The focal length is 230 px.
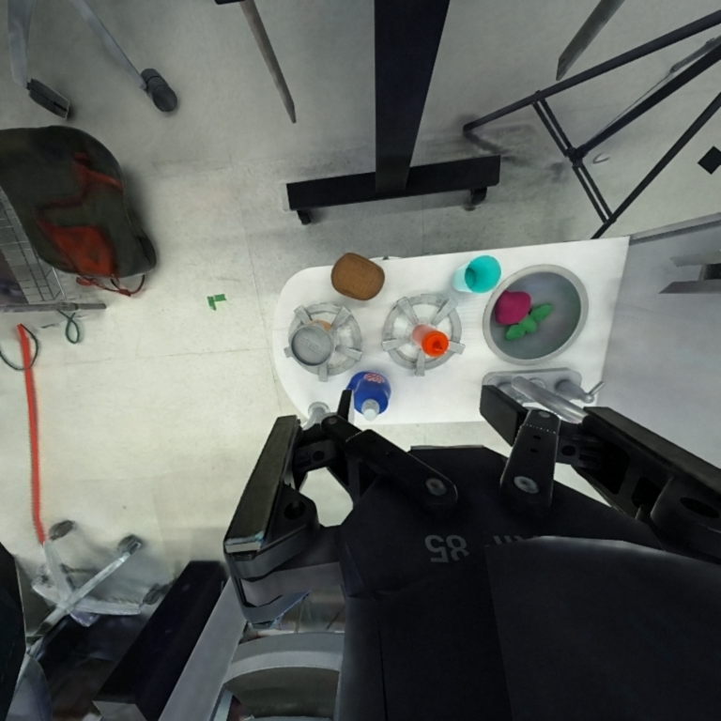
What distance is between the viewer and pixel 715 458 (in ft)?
0.869

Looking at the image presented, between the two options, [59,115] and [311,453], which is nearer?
[311,453]

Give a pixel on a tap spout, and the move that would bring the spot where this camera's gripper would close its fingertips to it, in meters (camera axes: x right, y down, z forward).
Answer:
(548, 399), offset (0.182, 0.022, 0.097)

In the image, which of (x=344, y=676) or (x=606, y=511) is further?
(x=606, y=511)

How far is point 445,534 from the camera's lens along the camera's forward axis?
5.9cm

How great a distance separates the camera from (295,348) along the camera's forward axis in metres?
0.344

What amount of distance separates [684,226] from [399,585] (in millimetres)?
504

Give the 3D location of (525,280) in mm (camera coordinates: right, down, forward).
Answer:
(284, -139, 389)

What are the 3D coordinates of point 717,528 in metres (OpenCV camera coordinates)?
(0.086, 0.040, 0.054)

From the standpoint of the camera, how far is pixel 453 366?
16.04 inches

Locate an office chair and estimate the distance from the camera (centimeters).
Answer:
(17, 52), 60.0 centimeters

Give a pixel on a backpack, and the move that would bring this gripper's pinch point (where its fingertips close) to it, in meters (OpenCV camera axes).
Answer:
(62, 213), offset (-0.934, -0.465, 0.511)

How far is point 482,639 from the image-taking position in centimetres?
2.6

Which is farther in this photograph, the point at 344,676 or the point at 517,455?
the point at 517,455

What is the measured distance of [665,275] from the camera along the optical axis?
0.986 feet

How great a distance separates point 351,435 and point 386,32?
436 millimetres

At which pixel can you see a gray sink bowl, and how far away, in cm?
(563, 289), 37.7 cm

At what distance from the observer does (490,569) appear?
0.030 m

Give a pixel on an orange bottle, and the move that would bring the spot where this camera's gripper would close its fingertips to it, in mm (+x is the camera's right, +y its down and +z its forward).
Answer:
(429,339), offset (52, -51, 125)

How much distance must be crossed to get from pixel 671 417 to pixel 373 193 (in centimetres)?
76.1

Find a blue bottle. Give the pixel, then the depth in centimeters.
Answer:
[378,390], 33.8 centimeters

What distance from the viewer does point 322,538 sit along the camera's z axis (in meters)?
0.065

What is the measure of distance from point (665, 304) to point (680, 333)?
0.140ft
